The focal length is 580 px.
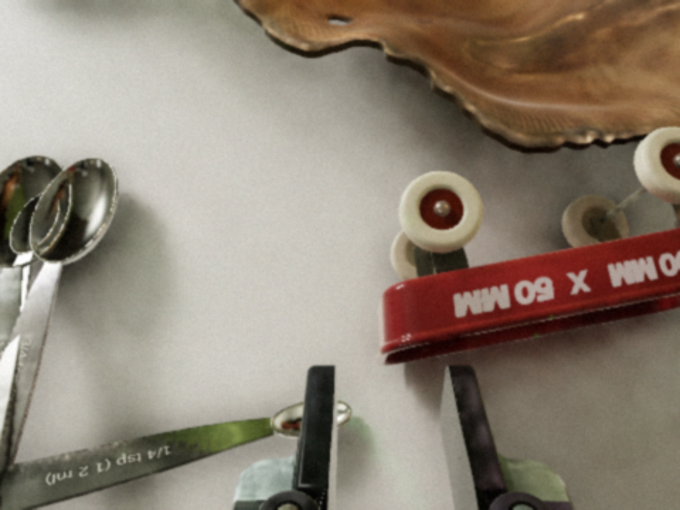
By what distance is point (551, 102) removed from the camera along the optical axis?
0.18 metres

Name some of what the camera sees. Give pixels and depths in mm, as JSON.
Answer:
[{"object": "toy cart", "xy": [472, 298], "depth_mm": 140}]

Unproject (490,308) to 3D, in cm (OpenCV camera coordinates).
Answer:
(3.6, 1.3, 13.9)

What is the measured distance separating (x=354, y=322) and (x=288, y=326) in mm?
22

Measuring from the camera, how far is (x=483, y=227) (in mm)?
203

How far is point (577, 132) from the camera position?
0.16 meters

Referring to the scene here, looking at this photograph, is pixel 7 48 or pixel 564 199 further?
pixel 7 48

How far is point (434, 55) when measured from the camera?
0.18 metres

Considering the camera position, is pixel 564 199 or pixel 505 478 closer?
pixel 505 478

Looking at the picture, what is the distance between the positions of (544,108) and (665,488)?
11.5 cm

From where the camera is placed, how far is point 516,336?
18.2 cm

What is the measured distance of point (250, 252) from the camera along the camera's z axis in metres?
0.20

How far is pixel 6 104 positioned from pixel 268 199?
0.399 feet

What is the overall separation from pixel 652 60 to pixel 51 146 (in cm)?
21.9

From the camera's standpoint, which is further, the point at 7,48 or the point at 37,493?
the point at 7,48

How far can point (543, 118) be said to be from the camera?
16.3 centimetres

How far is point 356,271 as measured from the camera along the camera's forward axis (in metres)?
0.20

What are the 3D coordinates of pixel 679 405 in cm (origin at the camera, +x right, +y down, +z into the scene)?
(10.2, 4.6, 17.3)
